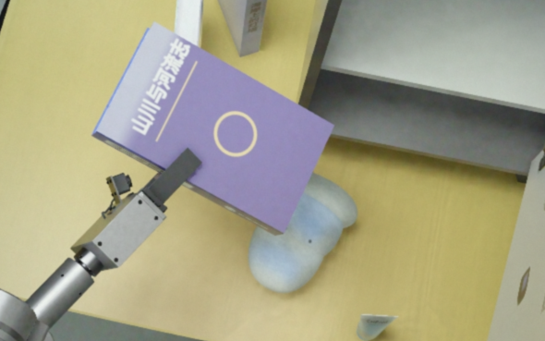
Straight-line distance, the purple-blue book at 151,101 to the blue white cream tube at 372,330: 1.7 feet.
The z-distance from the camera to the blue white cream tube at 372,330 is 6.0 feet.
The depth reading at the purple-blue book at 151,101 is 5.0 feet.
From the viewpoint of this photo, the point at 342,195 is 6.0 feet away.
